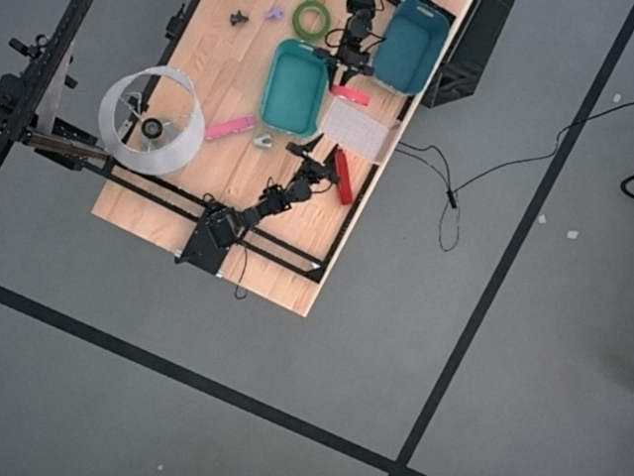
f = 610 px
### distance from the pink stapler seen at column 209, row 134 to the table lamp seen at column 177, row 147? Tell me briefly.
0.45 metres

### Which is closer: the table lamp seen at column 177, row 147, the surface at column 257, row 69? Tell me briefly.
The table lamp seen at column 177, row 147 is nearer the lens.

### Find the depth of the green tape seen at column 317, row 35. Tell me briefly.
It's 1.93 metres away.

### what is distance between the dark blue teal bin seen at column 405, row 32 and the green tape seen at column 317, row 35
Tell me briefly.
Best guess: 0.30 metres.

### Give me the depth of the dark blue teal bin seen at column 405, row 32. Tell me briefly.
2.01 metres, roughly.

